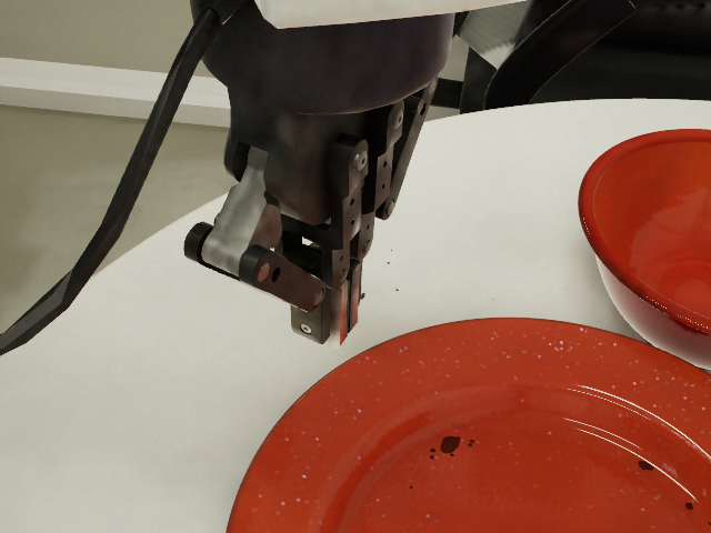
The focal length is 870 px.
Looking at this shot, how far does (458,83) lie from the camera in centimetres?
118.3

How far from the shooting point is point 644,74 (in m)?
1.126

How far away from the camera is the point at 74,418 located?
1.390 ft

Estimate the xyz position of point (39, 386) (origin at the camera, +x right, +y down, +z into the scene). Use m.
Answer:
(-0.158, 0.060, 0.437)

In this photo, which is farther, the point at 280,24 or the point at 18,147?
the point at 18,147

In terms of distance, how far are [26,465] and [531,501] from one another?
0.231 m

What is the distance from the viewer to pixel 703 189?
51.3 cm

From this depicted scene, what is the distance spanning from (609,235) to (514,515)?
187mm

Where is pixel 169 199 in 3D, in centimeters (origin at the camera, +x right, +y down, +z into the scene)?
(-35.9, -13.0, 167.9)

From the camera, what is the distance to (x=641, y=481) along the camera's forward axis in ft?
1.292

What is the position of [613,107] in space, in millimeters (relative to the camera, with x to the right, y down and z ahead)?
(186, -115, 628)

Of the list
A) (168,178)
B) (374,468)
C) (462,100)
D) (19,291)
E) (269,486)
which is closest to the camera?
(269,486)

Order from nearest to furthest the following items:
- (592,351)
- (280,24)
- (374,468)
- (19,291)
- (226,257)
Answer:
(280,24) < (226,257) < (374,468) < (592,351) < (19,291)

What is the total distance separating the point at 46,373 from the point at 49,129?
59.53 inches

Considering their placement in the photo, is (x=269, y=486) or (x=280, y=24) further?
(x=269, y=486)

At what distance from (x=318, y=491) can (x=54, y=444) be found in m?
0.134

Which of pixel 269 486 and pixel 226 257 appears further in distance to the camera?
pixel 269 486

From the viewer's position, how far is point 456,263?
19.99 inches

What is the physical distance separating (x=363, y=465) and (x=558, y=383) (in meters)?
0.102

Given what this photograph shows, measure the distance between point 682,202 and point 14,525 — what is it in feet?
1.307

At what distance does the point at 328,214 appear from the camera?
11.05 inches

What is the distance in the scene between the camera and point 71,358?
45.0 centimetres

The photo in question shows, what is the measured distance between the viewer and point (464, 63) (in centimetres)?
167.0
